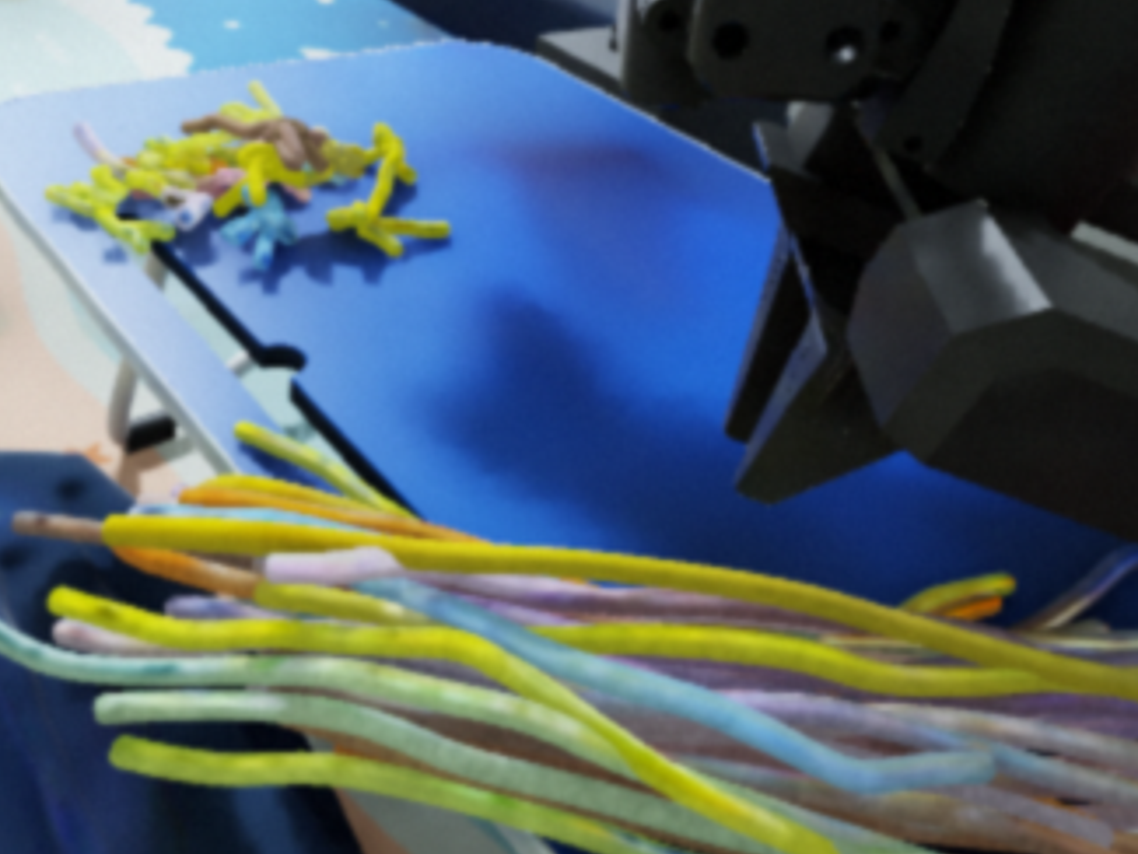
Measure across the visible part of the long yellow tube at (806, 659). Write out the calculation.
Physical span ≈ 13.8 cm
Edges: (555, 626), (1047, 692)
Apparent span = √((1047 - 555)² + (692 - 626)²) = 496 px
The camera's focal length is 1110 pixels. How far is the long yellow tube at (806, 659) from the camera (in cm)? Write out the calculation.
Distance = focal length · physical span / apparent span = 1110 · 13.8 / 496 = 30.9 cm
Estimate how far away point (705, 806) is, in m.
0.28
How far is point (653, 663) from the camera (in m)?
0.31
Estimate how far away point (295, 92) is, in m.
0.70
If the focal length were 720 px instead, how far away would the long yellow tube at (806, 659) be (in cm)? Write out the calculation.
Distance = focal length · physical span / apparent span = 720 · 13.8 / 496 = 20.0 cm
